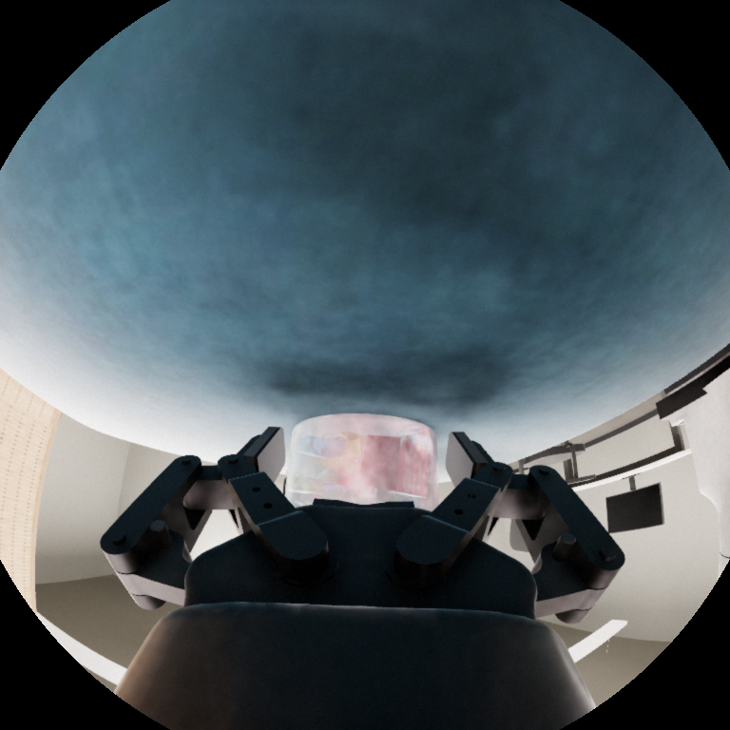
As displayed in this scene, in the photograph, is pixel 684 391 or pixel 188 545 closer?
pixel 188 545

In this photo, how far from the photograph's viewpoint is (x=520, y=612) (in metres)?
0.04

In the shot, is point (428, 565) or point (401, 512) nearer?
point (428, 565)

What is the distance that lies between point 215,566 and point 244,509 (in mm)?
19

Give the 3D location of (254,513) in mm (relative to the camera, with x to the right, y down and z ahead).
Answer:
(-28, 38, 62)

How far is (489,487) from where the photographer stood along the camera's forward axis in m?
0.07

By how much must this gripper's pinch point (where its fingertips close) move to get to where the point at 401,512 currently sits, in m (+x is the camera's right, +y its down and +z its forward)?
(0.010, 0.001, -0.073)

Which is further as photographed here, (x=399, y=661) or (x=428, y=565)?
(x=428, y=565)

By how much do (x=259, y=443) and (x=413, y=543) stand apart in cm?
8.6

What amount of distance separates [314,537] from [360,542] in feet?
0.05

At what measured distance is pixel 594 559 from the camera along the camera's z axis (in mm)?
42

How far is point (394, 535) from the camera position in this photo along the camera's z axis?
0.211ft

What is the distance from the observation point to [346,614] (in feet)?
0.07

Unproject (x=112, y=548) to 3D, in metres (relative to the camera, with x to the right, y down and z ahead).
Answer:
(-0.062, 0.045, 0.040)

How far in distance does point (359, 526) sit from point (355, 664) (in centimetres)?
5.7

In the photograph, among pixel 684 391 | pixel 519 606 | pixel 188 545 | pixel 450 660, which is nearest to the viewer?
pixel 450 660

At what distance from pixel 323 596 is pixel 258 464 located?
6.9cm

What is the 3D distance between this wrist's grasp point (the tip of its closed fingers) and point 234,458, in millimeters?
72

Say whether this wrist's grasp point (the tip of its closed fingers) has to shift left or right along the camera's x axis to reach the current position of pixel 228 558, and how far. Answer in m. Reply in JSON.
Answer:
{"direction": "left", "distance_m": 0.033}

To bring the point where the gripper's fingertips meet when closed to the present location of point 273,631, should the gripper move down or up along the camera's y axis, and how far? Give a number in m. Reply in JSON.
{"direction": "up", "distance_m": 0.016}

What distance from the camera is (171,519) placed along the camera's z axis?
0.06m

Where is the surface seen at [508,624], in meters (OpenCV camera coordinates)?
(0.016, 0.029, 0.019)

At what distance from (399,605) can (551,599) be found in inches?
1.51

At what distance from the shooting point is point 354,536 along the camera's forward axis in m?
0.06

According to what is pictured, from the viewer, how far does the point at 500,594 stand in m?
0.04

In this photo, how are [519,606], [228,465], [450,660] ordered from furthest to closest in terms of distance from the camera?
[228,465] > [519,606] > [450,660]

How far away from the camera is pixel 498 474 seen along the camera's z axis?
0.09 m
